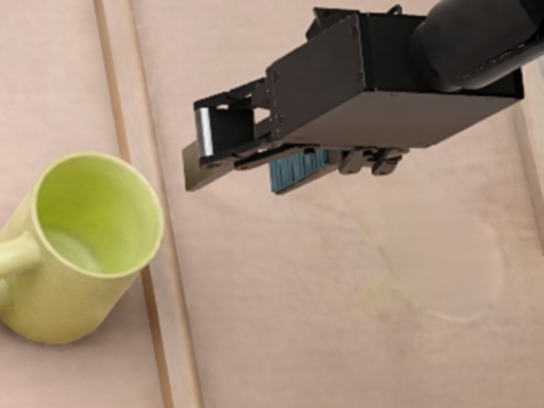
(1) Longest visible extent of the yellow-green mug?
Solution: 0.4 ft
